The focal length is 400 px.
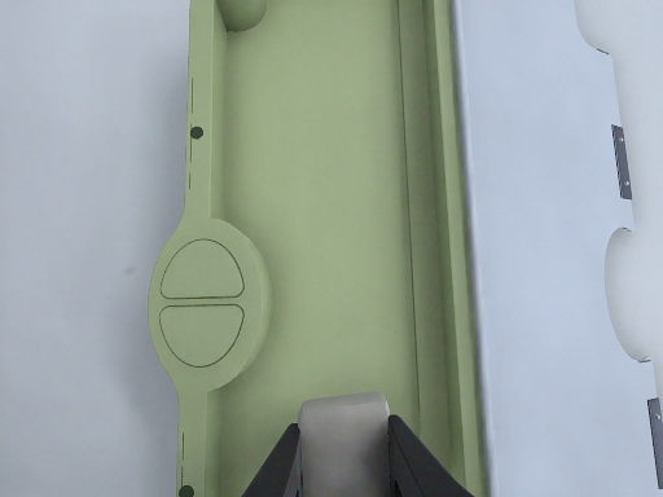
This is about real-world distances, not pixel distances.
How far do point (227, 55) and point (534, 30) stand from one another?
0.118m

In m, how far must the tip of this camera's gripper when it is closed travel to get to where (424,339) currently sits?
0.044

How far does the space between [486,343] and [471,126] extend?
0.070 metres

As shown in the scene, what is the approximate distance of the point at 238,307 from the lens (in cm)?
12.2

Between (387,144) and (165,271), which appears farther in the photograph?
(387,144)

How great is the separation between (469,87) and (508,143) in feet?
0.077

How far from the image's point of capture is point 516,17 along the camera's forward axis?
150 millimetres

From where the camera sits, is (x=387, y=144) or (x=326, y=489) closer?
(x=326, y=489)

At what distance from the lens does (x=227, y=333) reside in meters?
0.120

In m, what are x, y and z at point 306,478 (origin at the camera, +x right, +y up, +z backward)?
(-0.006, -0.056, -0.097)

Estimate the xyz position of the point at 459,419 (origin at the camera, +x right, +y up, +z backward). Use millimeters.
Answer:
(38, -51, -120)

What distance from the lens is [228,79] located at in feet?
0.496

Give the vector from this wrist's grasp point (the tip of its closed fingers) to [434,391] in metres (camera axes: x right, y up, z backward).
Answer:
(0.031, 0.003, -0.026)

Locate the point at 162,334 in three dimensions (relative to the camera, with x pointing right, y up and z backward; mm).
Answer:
(-51, -26, -121)

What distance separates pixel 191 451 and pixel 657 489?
0.549 ft

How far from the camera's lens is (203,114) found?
13.1 centimetres

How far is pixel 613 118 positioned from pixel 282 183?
14.3cm

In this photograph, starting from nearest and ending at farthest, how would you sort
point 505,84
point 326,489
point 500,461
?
point 326,489
point 500,461
point 505,84

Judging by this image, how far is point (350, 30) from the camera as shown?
15.4cm

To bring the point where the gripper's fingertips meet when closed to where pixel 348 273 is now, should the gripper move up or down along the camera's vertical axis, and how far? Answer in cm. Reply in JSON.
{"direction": "up", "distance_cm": 4.2}

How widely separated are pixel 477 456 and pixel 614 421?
2.52 inches

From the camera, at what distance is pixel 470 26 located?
138mm

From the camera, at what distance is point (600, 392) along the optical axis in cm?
14.1

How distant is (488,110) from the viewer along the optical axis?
0.136m

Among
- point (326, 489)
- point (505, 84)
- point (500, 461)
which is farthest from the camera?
point (505, 84)

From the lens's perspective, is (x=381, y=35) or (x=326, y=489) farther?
(x=381, y=35)

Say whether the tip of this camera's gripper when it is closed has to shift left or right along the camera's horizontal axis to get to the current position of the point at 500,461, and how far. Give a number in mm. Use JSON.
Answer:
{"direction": "right", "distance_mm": 46}
